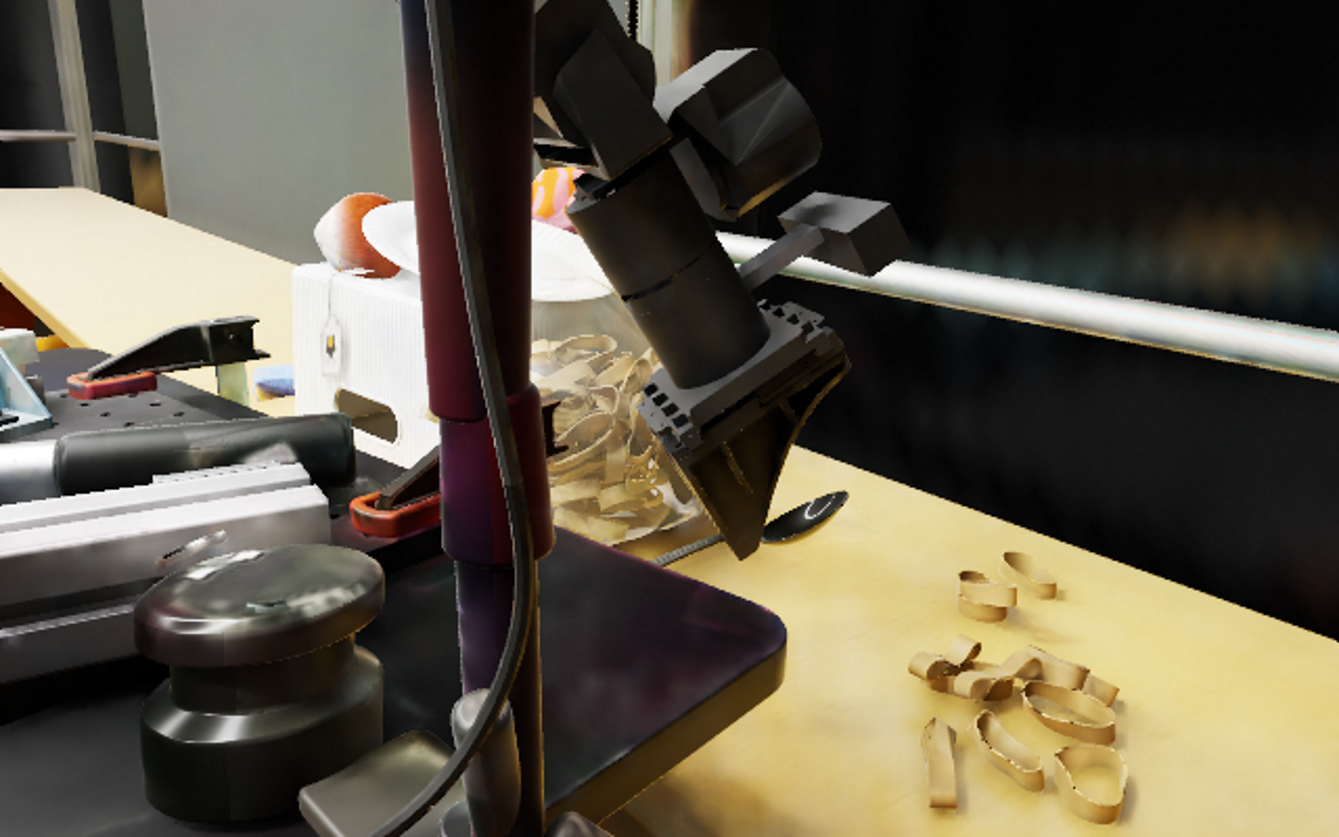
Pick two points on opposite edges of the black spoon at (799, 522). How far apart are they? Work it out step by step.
Real size ≈ 5.3 cm
Opposite edges: (761, 542), (847, 499)
Size in pixels = √((847 − 761)² + (542 − 499)²) = 96 px
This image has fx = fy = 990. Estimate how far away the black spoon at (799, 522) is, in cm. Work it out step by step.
Distance from the camera = focal length × real size / size in pixels = 990 × 5.3 / 96 = 54.7 cm
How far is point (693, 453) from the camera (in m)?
0.485
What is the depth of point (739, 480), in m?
0.510
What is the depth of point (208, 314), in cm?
145.6
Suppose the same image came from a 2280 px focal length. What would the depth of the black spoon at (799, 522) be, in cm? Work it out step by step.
Distance from the camera = focal length × real size / size in pixels = 2280 × 5.3 / 96 = 125.9 cm
